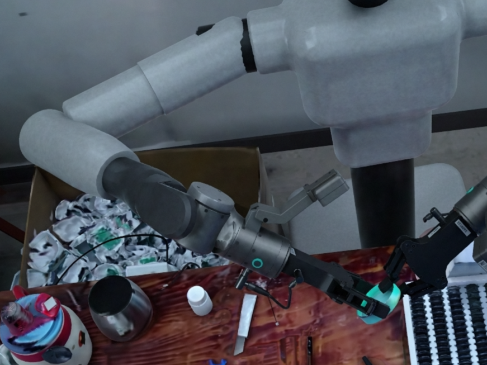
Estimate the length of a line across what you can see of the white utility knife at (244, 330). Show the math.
True span ≈ 11.4 cm
Edges: (240, 352), (251, 294)
Span in the image = √((251 − 240)² + (352 − 294)²) = 59 px
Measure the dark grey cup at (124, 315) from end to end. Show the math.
True span ≈ 12.6 cm
Edges: (99, 280), (139, 335)
Span in the image = √((139 − 99)² + (335 − 280)²) = 68 px
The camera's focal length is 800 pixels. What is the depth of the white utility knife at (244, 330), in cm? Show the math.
Distance = focal length × true span ÷ span in the image = 800 × 11.4 ÷ 59 = 154.6 cm
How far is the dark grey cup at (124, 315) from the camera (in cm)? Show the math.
Distance = focal length × true span ÷ span in the image = 800 × 12.6 ÷ 68 = 148.2 cm
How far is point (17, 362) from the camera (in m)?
1.378
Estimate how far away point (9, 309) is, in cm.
129.9
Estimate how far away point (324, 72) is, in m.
1.203
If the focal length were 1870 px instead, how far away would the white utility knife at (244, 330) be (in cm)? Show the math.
Distance = focal length × true span ÷ span in the image = 1870 × 11.4 ÷ 59 = 361.3 cm
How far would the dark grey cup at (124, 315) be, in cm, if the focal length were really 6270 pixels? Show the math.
Distance = focal length × true span ÷ span in the image = 6270 × 12.6 ÷ 68 = 1161.8 cm
